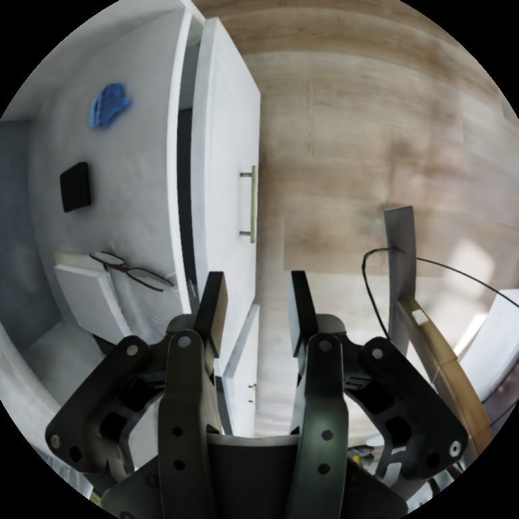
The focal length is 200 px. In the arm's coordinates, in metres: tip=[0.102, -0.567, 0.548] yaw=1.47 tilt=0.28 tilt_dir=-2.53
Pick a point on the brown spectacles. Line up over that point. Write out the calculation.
Brown spectacles: pixel (178, 283)
Spot straight below the gripper: (291, 200)
Gap right in the image ≈ -0.089 m
Gap up in the image ≈ -0.038 m
Image right, in the arm's axes = (cos(yaw), sin(yaw)) = (cos(1.47), sin(1.47)) = (0.101, 0.995)
Image up, in the arm's axes = (-sin(yaw), cos(yaw)) = (-0.995, 0.101)
Move = gap right × image right + gap up × image up = -0.089 × (0.101, 0.995) + (-0.038) × (-0.995, 0.101) = (0.029, -0.092) m
Target = tip + move = (0.102, -0.567) + (0.029, -0.092) = (0.131, -0.659) m
Length of the move = √(0.029² + (-0.092)²) = 0.096 m
Lined up before moving (within 0.02 m)? 0.096 ≥ 0.02, so no
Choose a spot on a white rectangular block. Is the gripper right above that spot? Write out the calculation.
White rectangular block: pixel (94, 315)
Spot straight below the gripper: (291, 200)
Gap right in the image ≈ -0.275 m
Gap up in the image ≈ -0.122 m
Image right, in the arm's axes = (cos(yaw), sin(yaw)) = (cos(1.47), sin(1.47)) = (0.101, 0.995)
Image up, in the arm's axes = (-sin(yaw), cos(yaw)) = (-0.995, 0.101)
Move = gap right × image right + gap up × image up = -0.275 × (0.101, 0.995) + (-0.122) × (-0.995, 0.101) = (0.094, -0.286) m
Target = tip + move = (0.102, -0.567) + (0.094, -0.286) = (0.196, -0.853) m
Length of the move = √(0.094² + (-0.286)²) = 0.301 m
Lined up (within 0.02 m)? 0.301 ≥ 0.02, so no
